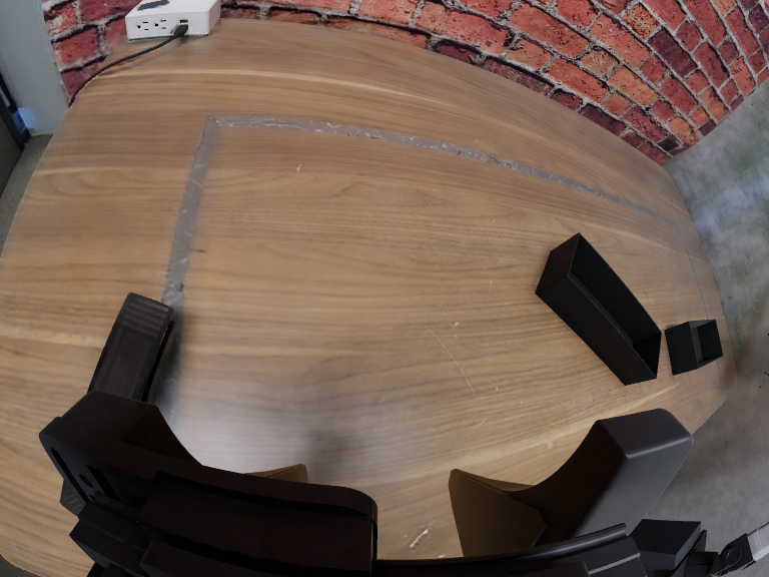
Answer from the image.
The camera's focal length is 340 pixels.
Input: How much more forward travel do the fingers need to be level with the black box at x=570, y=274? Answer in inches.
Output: 10.6 in
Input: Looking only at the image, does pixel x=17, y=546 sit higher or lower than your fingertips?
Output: Lower
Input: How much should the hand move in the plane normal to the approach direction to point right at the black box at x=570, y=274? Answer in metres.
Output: 0.238 m to the right; 0.022 m up
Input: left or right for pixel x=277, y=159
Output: Left
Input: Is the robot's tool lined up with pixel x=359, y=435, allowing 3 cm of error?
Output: No
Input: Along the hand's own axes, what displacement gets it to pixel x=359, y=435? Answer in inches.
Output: 0.7 in to the left; 2.2 in down; 3.4 in forward
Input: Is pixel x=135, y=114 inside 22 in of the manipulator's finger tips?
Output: Yes
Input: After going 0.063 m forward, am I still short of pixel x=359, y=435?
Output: Yes
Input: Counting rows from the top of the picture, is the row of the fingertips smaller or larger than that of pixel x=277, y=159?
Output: Larger
